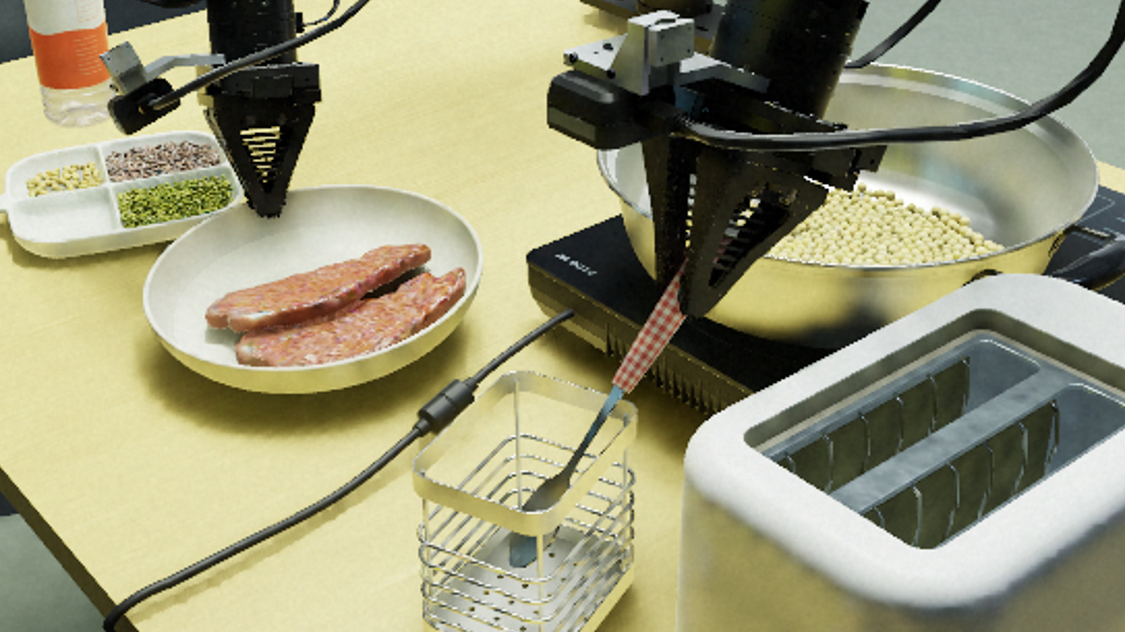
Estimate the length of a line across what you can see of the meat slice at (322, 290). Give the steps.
True size: about 14.6 cm
Endpoints: (209, 325), (430, 257)
Size in the image = sqrt((430 - 209)^2 + (325 - 257)^2) = 231 px
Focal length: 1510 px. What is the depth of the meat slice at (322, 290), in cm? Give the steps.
Distance from the camera = focal length * true size / size in the image = 1510 * 14.6 / 231 = 95.4 cm
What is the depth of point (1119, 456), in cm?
54.4
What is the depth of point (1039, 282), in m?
0.65
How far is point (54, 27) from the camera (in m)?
1.21
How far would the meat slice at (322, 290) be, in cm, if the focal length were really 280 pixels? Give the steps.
Distance from the camera = focal length * true size / size in the image = 280 * 14.6 / 231 = 17.7 cm
